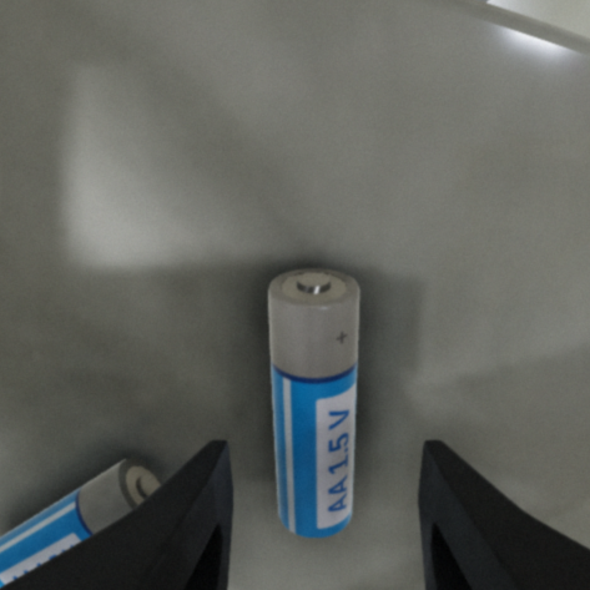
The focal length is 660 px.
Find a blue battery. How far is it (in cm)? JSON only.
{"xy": [318, 388], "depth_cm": 10.0}
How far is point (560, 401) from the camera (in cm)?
12.1
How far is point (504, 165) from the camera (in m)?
0.102
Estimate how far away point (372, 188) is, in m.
0.103
